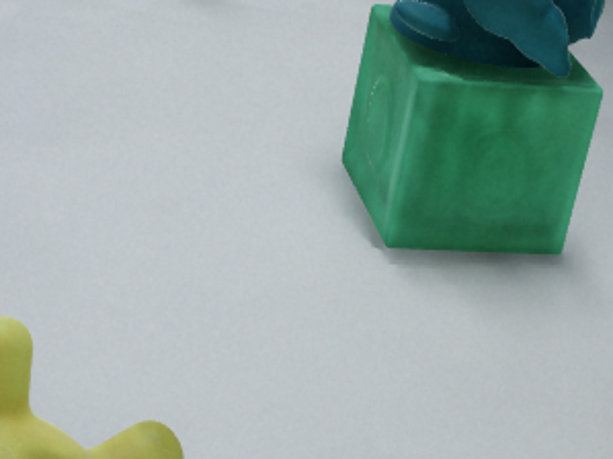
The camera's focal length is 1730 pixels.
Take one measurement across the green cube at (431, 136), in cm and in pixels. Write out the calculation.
Real size ≈ 7.5 cm
Opposite edges: (348, 115), (582, 176)
Size in the image = sqrt((582 - 348)^2 + (176 - 115)^2) = 242 px
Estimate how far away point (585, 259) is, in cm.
50.0
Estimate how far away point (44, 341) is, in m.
0.418
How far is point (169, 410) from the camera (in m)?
0.399
